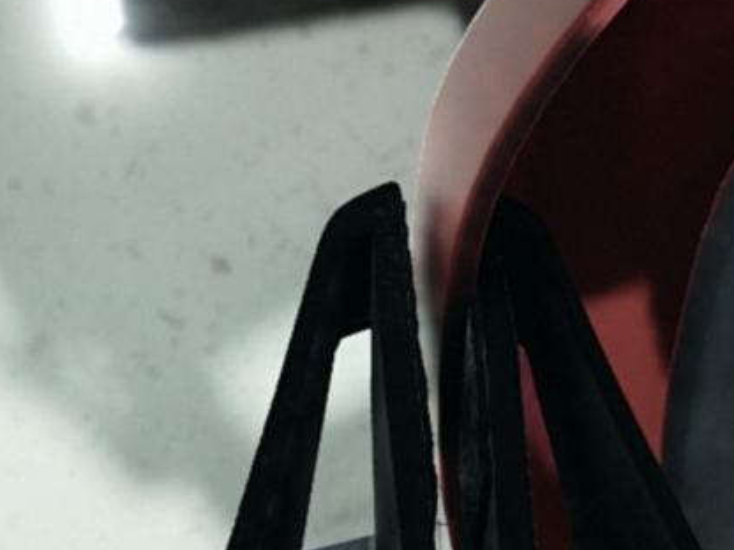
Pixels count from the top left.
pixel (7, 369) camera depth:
20.0 cm
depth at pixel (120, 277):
19.8 cm
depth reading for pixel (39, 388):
20.3 cm
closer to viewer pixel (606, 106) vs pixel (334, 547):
Pixel (606, 106)
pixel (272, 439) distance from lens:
8.9 cm
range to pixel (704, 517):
11.5 cm
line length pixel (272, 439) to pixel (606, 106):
6.8 cm
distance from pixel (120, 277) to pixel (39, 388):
2.4 cm
